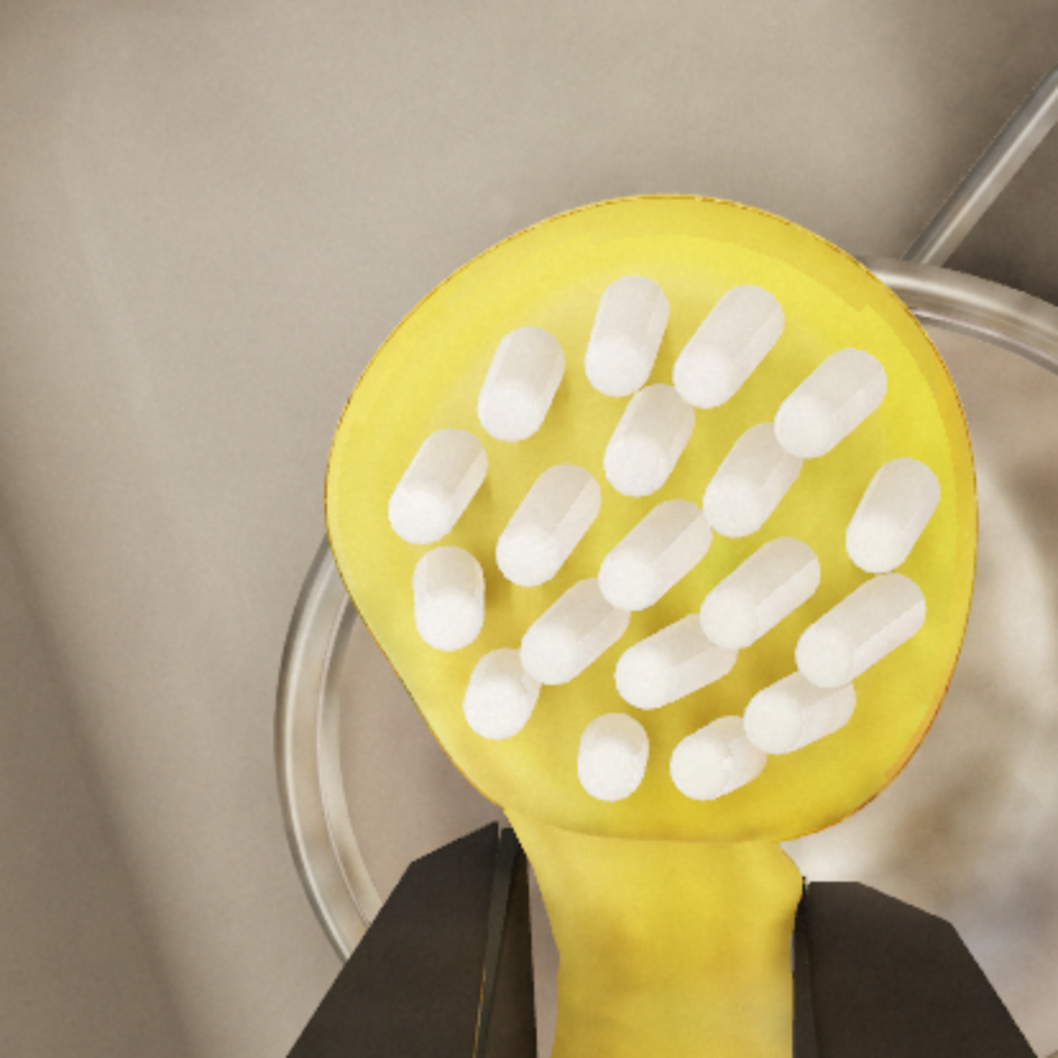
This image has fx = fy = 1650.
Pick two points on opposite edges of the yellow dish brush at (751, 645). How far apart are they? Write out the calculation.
True span ≈ 3.6 cm
Endpoints: (444, 752), (975, 568)
Span in pixels = √((975 - 444)² + (752 - 568)²) = 562 px
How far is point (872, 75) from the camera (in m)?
0.165
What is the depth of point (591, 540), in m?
0.104
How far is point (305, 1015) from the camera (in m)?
0.201
